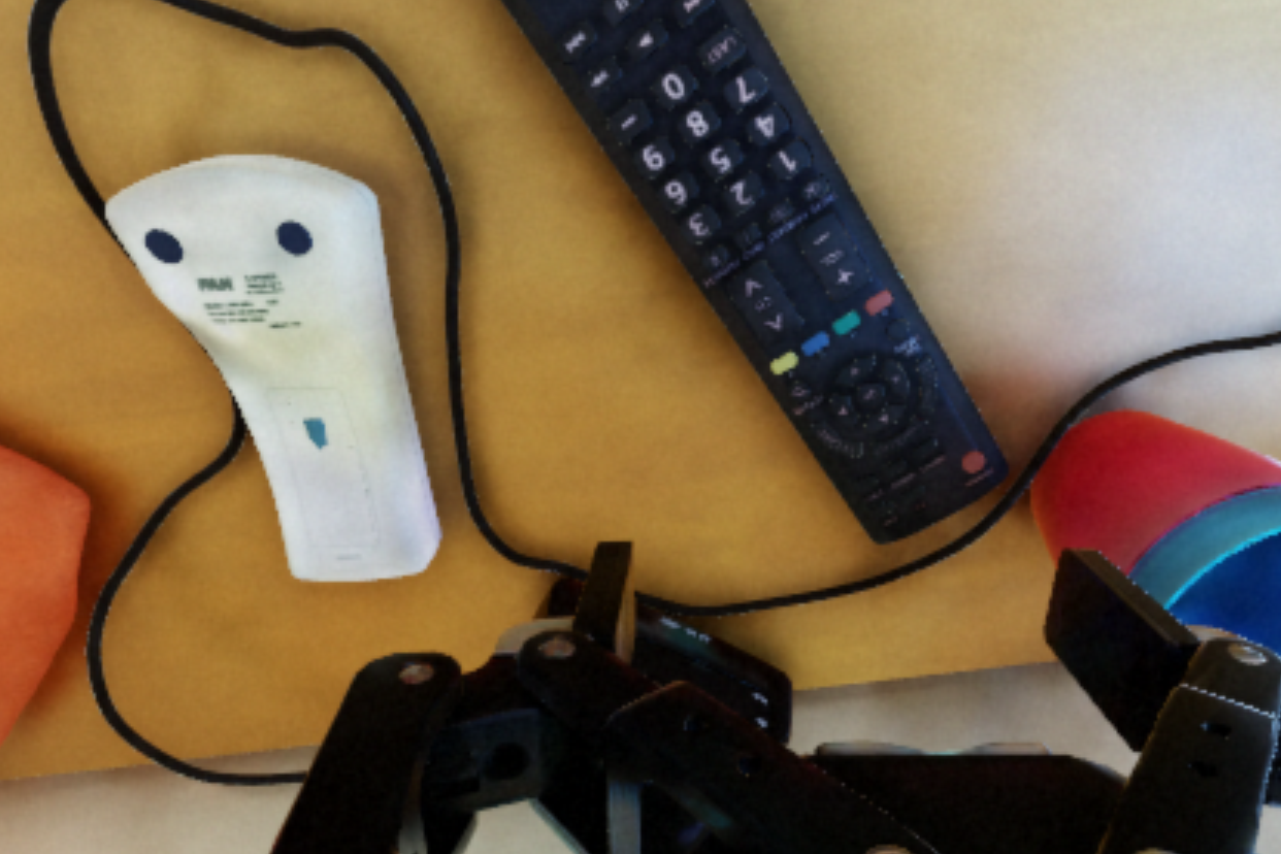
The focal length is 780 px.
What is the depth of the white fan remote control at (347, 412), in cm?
22.0
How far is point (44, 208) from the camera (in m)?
0.235
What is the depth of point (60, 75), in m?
0.220
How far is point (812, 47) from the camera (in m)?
0.220
